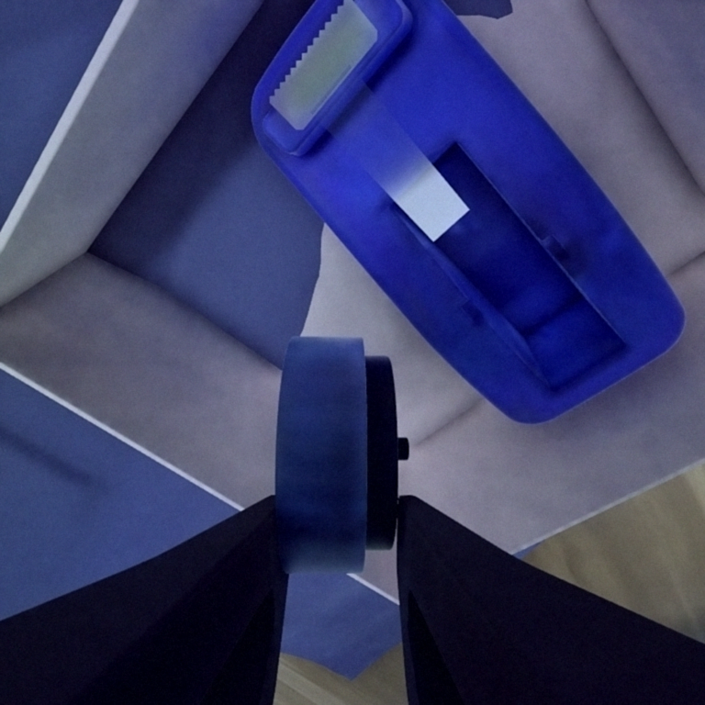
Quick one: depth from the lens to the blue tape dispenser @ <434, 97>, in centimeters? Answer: Approx. 10.1 centimeters.
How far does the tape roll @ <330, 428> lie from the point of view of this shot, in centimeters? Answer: Approx. 6.3 centimeters.
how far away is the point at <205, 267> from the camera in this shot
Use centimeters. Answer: Approx. 15.6 centimeters.
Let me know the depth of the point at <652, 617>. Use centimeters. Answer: Approx. 27.6 centimeters.
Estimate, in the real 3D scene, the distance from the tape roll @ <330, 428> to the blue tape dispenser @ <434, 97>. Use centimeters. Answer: Approx. 8.0 centimeters.
